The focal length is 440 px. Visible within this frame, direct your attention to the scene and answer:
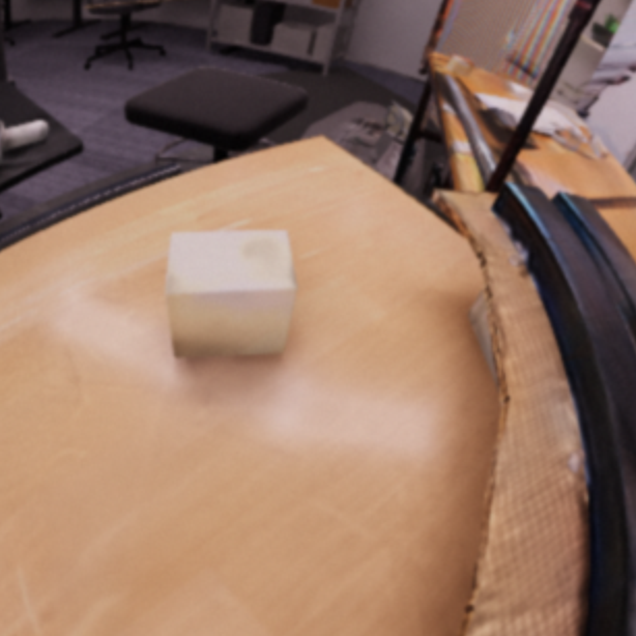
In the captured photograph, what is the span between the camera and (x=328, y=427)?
0.188 meters

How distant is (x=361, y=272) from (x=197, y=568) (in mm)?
181

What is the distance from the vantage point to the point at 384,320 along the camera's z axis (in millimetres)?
234

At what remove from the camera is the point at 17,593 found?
0.117m

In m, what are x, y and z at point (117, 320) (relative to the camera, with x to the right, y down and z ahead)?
(-0.102, 0.000, 0.207)

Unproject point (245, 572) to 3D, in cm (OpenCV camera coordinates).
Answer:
(-3.0, 9.4, 14.2)

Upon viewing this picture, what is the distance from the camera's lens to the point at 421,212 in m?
0.310

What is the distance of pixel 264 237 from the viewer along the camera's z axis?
0.192m

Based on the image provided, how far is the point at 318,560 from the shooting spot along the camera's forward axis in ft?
0.490

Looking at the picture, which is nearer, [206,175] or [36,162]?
[206,175]

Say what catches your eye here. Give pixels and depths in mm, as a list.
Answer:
- high stool [216,94]: 1216 mm
- pale block [249,284]: 172 mm
- long curved strip [622,541]: 94 mm

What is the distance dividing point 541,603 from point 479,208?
0.641 ft

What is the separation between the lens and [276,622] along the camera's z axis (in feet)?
0.431

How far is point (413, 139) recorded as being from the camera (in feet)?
4.954

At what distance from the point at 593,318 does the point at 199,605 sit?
0.188 meters

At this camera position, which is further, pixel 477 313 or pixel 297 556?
pixel 477 313

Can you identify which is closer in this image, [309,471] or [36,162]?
[309,471]

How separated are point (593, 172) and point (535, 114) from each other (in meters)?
0.577
